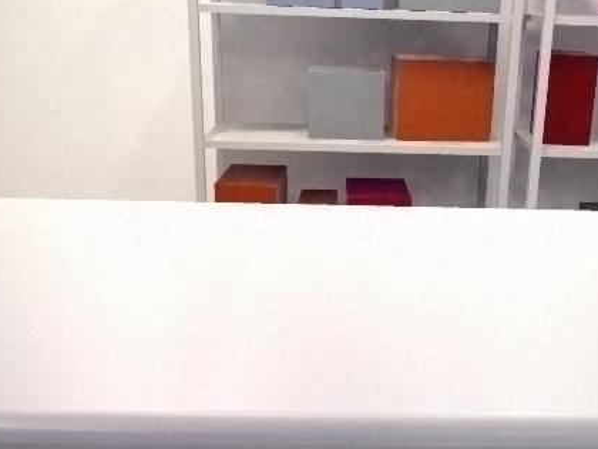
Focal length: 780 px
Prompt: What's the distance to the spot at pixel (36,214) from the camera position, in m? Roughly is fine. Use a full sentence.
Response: The spot at pixel (36,214) sits 0.25 metres from the camera.

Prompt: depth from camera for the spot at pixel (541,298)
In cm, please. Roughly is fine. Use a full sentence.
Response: Seen from the camera, the spot at pixel (541,298) lies at a depth of 18 centimetres.

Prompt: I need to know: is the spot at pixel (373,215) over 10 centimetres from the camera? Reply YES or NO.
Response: YES

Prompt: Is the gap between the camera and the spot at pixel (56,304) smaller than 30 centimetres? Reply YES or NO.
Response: YES

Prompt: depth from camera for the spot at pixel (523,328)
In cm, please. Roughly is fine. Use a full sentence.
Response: The estimated depth of the spot at pixel (523,328) from the camera is 16 centimetres.

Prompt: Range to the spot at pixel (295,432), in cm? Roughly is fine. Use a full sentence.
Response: The estimated depth of the spot at pixel (295,432) from the camera is 13 centimetres.

